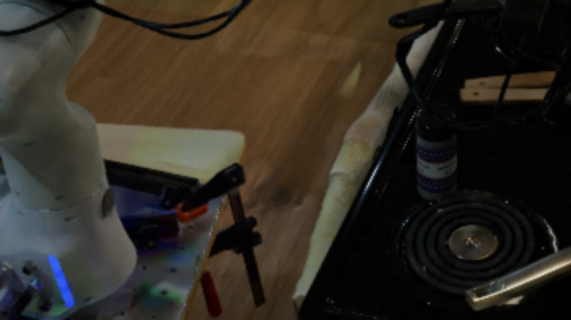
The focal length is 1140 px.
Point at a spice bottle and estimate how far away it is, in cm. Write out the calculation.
Pixel: (441, 154)
Opposite edges: (417, 166), (456, 166)
Size in the image = 456 - 417 = 39 px
True size ≈ 4.4 cm
Depth = focal length · true size / size in the image = 1140 · 4.4 / 39 = 128.6 cm
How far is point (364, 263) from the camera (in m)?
1.24
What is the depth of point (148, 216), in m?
1.52
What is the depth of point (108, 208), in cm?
136.1
